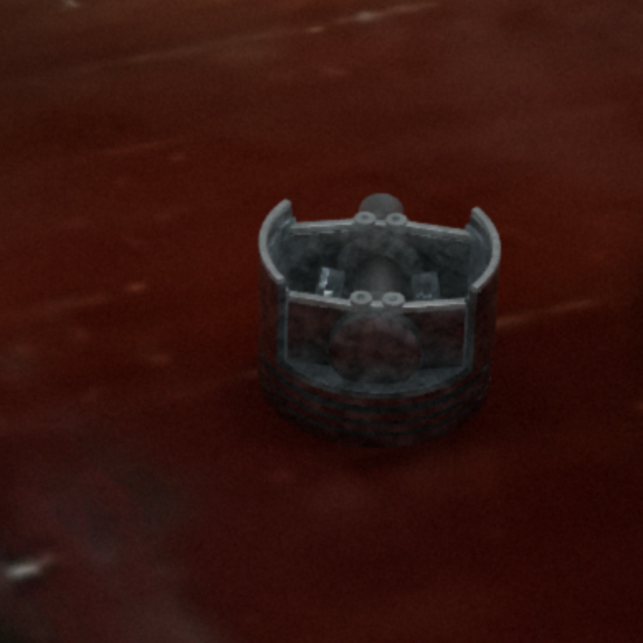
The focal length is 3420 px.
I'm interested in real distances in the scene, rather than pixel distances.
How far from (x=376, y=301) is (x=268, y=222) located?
1.20 inches

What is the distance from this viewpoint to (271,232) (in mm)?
711

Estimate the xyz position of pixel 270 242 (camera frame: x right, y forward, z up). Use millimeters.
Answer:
(-11, 710, 16)

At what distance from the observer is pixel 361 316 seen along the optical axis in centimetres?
69.4

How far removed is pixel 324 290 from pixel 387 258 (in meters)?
0.015

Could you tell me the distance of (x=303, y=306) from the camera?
0.698 m

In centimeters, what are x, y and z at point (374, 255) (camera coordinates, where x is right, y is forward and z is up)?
(1.1, 71.8, 1.4)

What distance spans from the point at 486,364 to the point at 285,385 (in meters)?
0.043

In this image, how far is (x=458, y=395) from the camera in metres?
0.706

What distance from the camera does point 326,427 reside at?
706mm

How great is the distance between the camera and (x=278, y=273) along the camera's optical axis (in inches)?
27.37

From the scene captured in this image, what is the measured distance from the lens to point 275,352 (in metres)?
0.705

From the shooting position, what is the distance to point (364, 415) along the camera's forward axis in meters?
0.701
